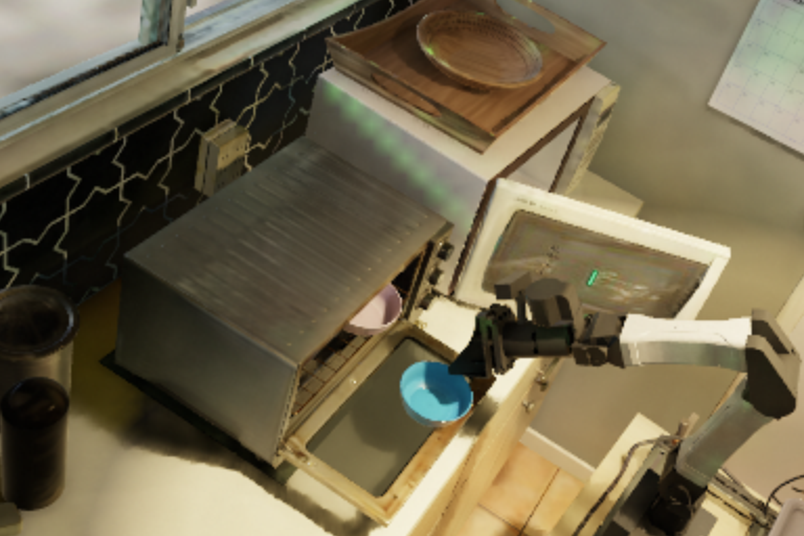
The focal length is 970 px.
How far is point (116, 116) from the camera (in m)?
1.434
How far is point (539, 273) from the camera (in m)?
1.738
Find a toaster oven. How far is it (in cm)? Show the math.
Location: (243, 258)
Edge pixels: (224, 446), (395, 190)
Size in the image = sqrt((395 - 224)^2 + (446 - 190)^2) = 308 px
Physical size ≈ 47.6 cm
Distance from the camera = focal length * physical size / size in the image = 970 * 47.6 / 308 = 149.9 cm
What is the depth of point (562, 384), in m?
2.657
